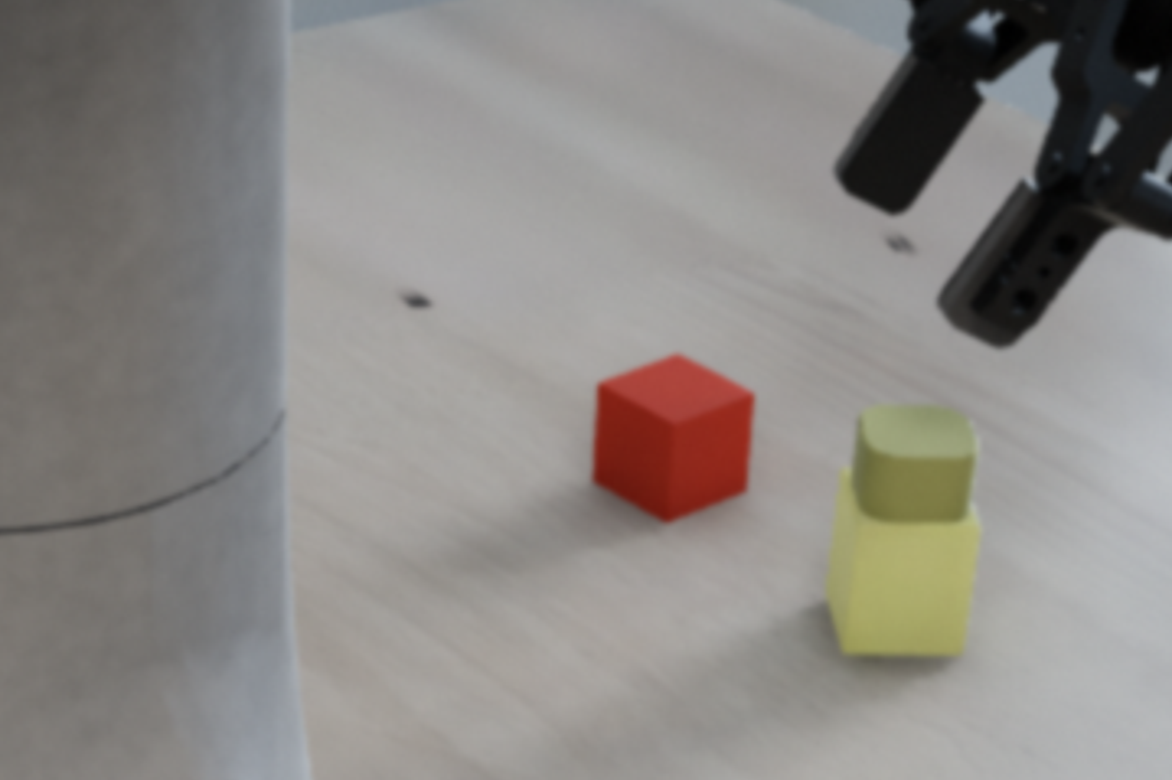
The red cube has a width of 1.7 inches.
